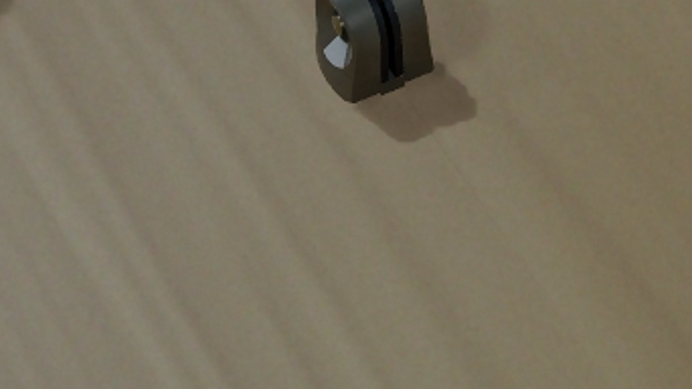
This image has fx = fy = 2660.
Prompt: what is distance of the spot at (527, 383) to the camera
Report lengths in centimeters.
Response: Measured from the camera, the spot at (527, 383) is 98.1 centimeters away.

Prompt: What distance separates the spot at (436, 229) from the camera, in centimeters?
Response: In this image, the depth of the spot at (436, 229) is roughly 103.0 centimeters.

Prompt: What depth would a depth sensor at the camera report for the spot at (322, 280), in centimeters?
Response: Measured from the camera, the spot at (322, 280) is 101.7 centimeters away.

Prompt: what is distance between the spot at (436, 229) and the spot at (527, 383)
Report lengths in centimeters.
Response: The spot at (436, 229) and the spot at (527, 383) are 8.1 centimeters apart.

Prompt: For the log: distance between the grey clip at (377, 15) and the spot at (23, 369), in centimeters?
Response: In the real scene, the grey clip at (377, 15) and the spot at (23, 369) are separated by 19.6 centimeters, point to point.

Prompt: I want to know how far the grey clip at (377, 15) is from the camera. Report lengths in centimeters.
Response: The depth at the grey clip at (377, 15) is 104.6 centimeters.

Prompt: In the actual world, the spot at (336, 385) is how far from the spot at (33, 13), in centimeters?
Response: The estimated distance from the spot at (33, 13) to the spot at (336, 385) is 23.4 centimeters.

Prompt: depth from camera for the spot at (274, 310)
Report lengths in centimeters.
Response: The z-distance from the camera to the spot at (274, 310) is 100.9 centimeters.

